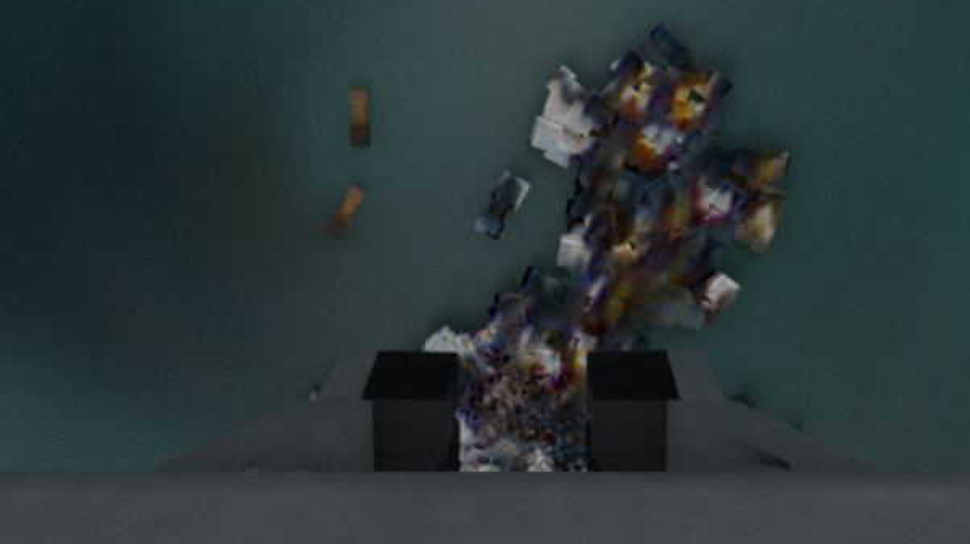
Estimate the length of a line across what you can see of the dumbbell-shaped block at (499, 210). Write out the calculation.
Real size ≈ 2.1 cm
Opposite edges: (486, 234), (518, 177)
Size in pixels = sqrt((518 - 486)^2 + (234 - 177)^2) = 65 px
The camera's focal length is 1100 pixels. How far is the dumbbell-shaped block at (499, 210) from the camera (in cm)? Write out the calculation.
Distance from the camera = focal length * real size / size in pixels = 1100 * 2.1 / 65 = 35.5 cm
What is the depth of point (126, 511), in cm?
8.0
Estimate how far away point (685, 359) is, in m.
0.131
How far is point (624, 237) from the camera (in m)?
0.338
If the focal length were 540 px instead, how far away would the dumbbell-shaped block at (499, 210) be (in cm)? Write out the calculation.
Distance from the camera = focal length * real size / size in pixels = 540 * 2.1 / 65 = 17.4 cm
